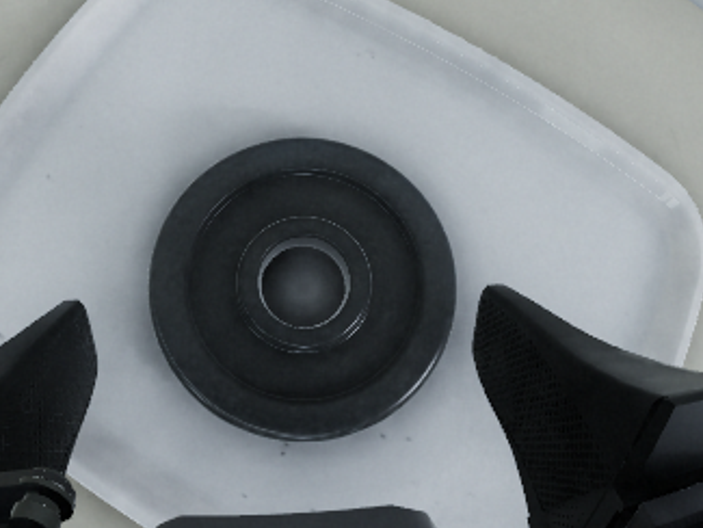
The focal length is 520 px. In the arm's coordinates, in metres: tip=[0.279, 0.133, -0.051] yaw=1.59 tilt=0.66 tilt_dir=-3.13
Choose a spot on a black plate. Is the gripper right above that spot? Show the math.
Black plate: pixel (202, 269)
Spot straight below the gripper: (284, 334)
Gap right in the picture ≈ -0.024 m
Gap up in the picture ≈ 0.019 m
Picture right, in the arm's axes = (cos(yaw), sin(yaw)) = (cos(1.59), sin(1.59)) = (-0.019, 1.000)
Picture up, in the arm's axes = (-sin(yaw), cos(yaw)) = (-1.000, -0.019)
Move = gap right × picture right + gap up × picture up = -0.024 × (-0.019, 1.000) + 0.019 × (-1.000, -0.019) = (-0.019, -0.024) m
Target = tip + move = (0.279, 0.133) + (-0.019, -0.024) = (0.260, 0.109) m
Distance to move = √((-0.019)² + (-0.024)²) = 0.031 m
Lined up (within 0.02 m)? 0.031 ≥ 0.02, so no
